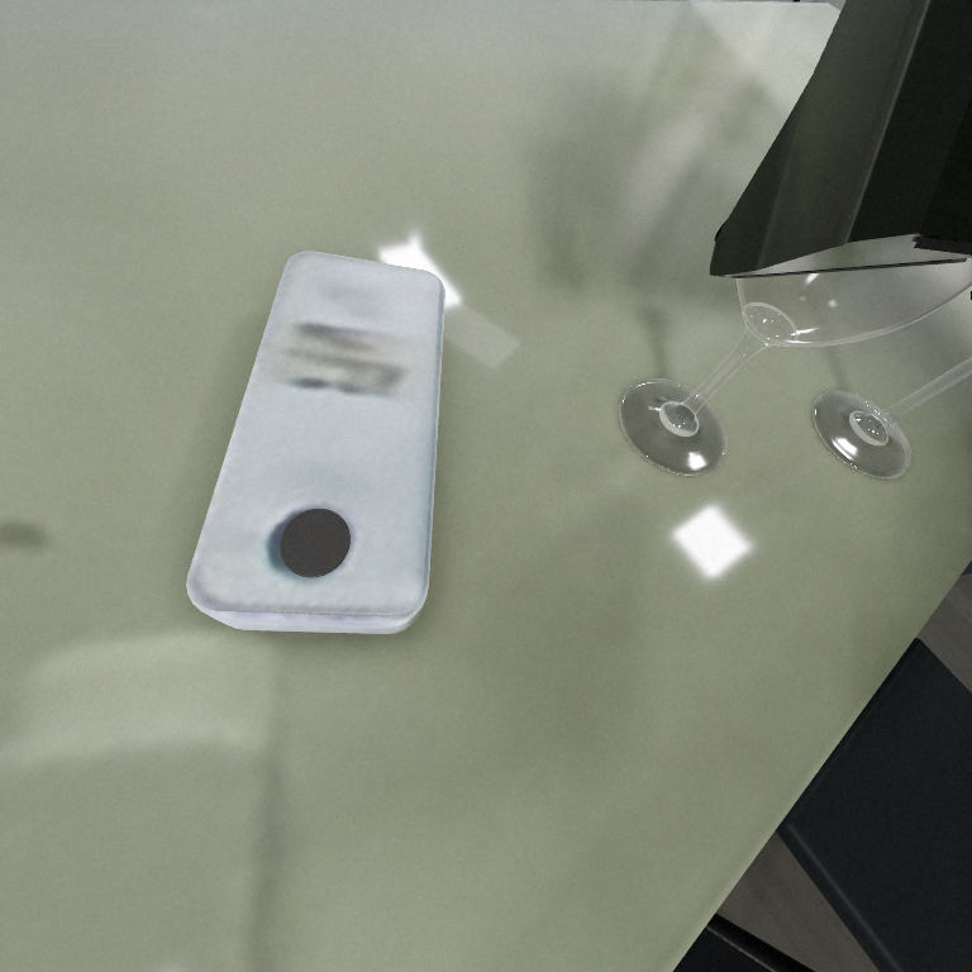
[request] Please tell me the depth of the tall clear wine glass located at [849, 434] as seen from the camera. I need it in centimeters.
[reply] ~23.1cm
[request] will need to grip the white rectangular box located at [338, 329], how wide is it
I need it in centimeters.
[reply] ~6.4cm
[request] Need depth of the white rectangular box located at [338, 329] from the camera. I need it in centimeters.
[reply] ~16.6cm
